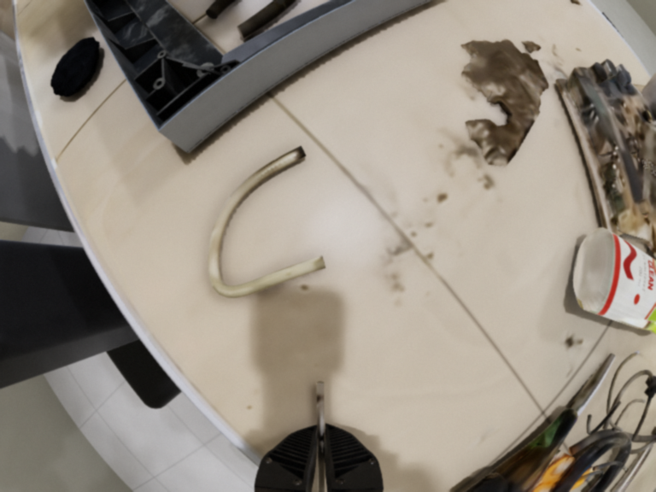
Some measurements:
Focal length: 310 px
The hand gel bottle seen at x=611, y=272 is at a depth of 12.8 centimetres.
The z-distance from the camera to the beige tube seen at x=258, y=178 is 16.4 centimetres.
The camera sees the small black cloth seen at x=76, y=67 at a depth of 15.8 centimetres.
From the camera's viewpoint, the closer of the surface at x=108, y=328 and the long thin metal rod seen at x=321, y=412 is the long thin metal rod seen at x=321, y=412.
